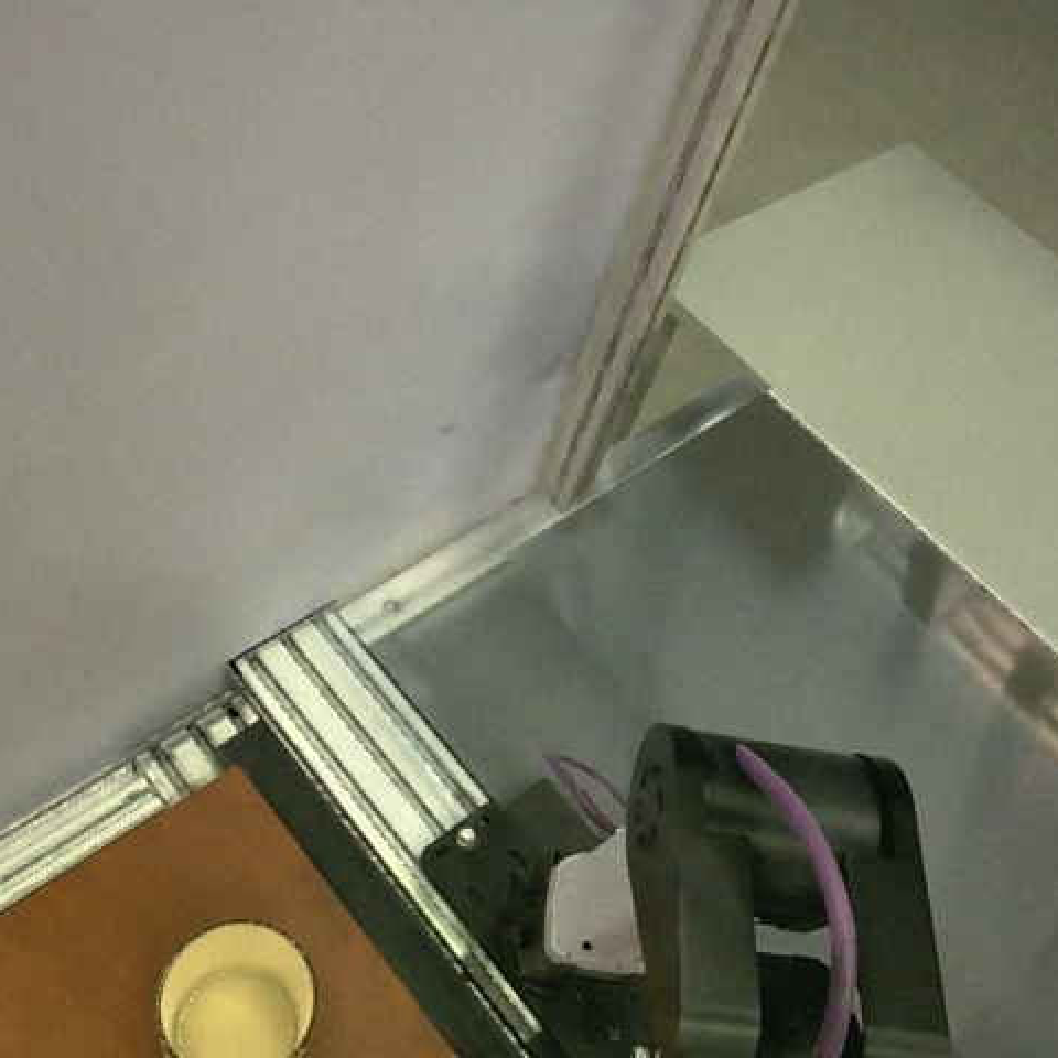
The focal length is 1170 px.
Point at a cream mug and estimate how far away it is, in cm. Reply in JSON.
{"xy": [267, 981], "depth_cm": 73.9}
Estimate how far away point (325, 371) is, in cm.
67.1
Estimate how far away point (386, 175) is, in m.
0.580
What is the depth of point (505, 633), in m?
0.924
